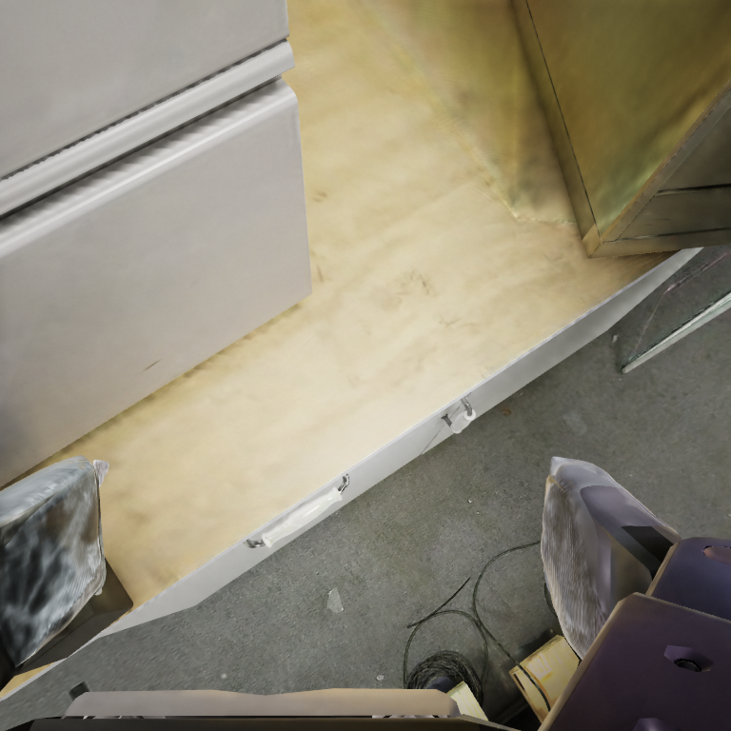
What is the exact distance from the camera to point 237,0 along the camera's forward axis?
0.271 m

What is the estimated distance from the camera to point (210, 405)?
599 millimetres

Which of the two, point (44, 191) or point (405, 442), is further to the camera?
point (405, 442)

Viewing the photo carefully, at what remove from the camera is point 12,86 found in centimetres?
23.9

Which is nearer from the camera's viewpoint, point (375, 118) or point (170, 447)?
point (170, 447)

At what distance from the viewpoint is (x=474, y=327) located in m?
0.641

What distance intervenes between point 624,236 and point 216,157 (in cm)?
47.7

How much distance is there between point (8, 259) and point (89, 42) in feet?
0.413

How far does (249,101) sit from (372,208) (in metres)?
0.355

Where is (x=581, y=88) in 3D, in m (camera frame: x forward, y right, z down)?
(0.643, 0.241, -0.309)

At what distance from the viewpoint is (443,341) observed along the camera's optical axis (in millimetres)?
634

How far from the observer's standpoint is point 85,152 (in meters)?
0.285

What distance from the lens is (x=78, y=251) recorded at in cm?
33.5

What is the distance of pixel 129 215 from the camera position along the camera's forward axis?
337mm

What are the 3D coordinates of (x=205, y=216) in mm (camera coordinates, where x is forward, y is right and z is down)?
(381, -106, -99)

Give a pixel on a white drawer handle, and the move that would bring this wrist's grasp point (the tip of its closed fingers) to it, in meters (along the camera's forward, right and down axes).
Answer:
(319, 505), offset (0.530, -0.044, 0.131)

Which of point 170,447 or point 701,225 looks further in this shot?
point 701,225

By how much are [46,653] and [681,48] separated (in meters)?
0.699
